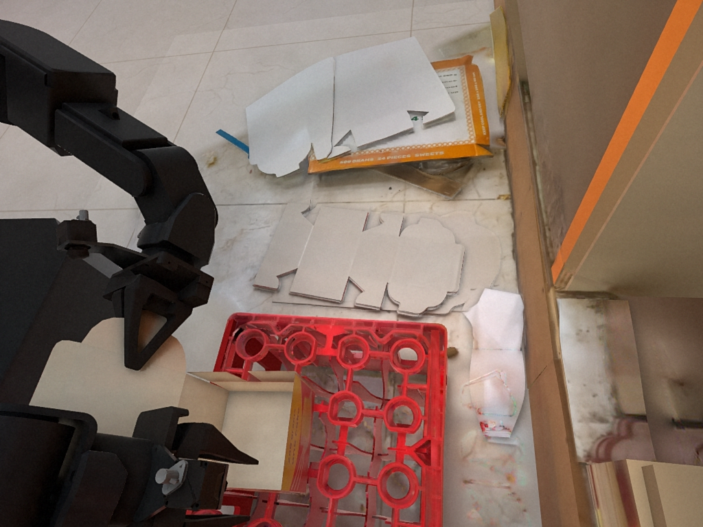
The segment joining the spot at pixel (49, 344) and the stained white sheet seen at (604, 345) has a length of 73.2 cm.
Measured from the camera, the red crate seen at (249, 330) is 54.2 cm away.
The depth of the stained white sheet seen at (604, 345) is 48.8 cm.
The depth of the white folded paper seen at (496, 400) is 63.8 cm.
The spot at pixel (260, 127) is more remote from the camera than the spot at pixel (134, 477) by 75.5 cm.
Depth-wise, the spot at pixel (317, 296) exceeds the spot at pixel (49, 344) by 19.8 cm.
